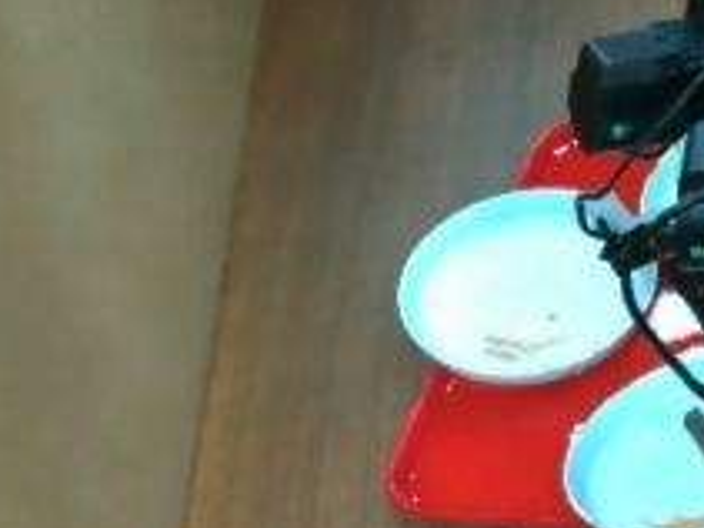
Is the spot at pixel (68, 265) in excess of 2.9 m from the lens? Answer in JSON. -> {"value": false}
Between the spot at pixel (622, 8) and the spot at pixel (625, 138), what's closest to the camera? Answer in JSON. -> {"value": "spot at pixel (625, 138)"}
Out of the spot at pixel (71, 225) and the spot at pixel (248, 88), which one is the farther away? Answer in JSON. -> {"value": "spot at pixel (248, 88)"}
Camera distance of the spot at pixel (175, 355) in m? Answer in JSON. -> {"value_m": 1.48}
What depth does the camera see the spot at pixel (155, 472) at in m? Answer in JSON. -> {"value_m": 1.40}
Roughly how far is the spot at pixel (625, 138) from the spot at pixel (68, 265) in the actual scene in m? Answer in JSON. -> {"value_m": 0.37}
